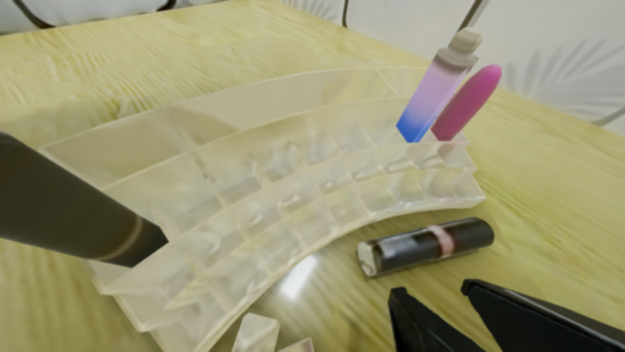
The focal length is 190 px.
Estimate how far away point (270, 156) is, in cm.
13.4
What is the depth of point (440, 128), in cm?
14.5
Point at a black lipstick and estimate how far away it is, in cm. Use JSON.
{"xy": [404, 256], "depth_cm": 10.1}
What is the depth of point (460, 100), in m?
0.128
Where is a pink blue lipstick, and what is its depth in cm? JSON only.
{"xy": [434, 82], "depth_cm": 11.3}
